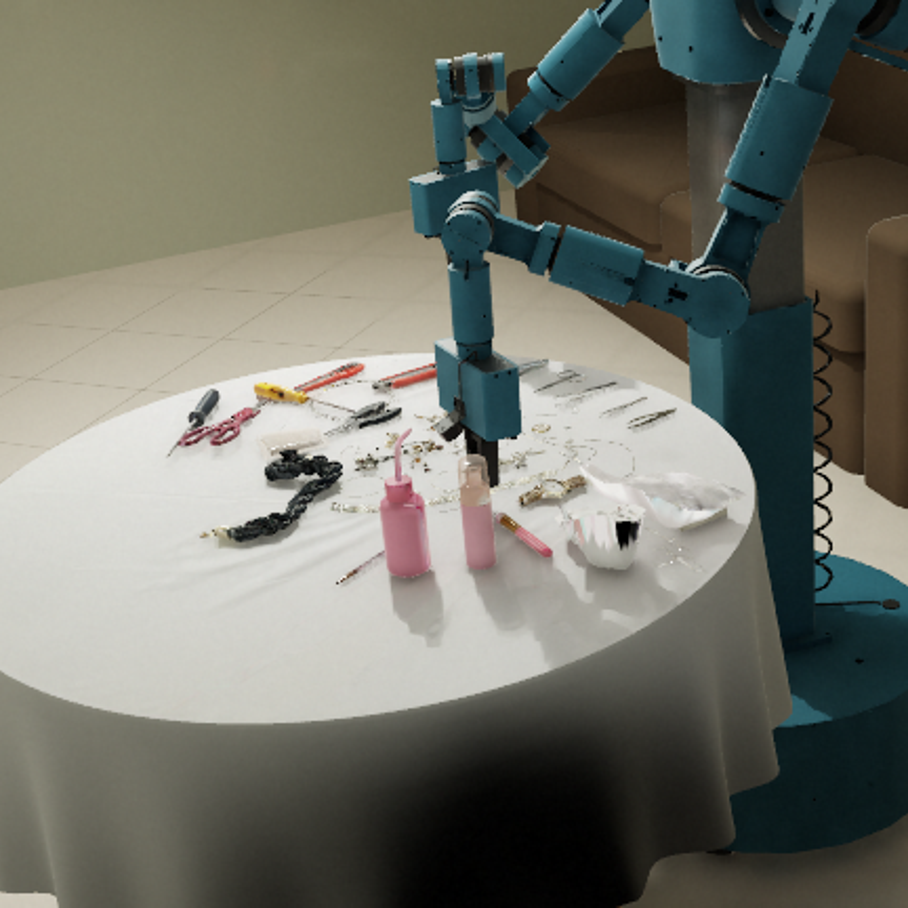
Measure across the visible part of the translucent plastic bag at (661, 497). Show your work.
True size: about 15.3 cm
Opposite edges: (599, 492), (733, 504)
Size in the image = sqrt((733 - 599)^2 + (504 - 492)^2) = 135 px
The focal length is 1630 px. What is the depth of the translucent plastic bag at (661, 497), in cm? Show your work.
Depth = focal length * true size / size in the image = 1630 * 15.3 / 135 = 184.7 cm
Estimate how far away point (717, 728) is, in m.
1.794
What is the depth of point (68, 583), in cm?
192.6
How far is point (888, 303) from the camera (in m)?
3.357
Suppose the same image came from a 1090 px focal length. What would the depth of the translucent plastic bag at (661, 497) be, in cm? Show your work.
Depth = focal length * true size / size in the image = 1090 * 15.3 / 135 = 123.5 cm
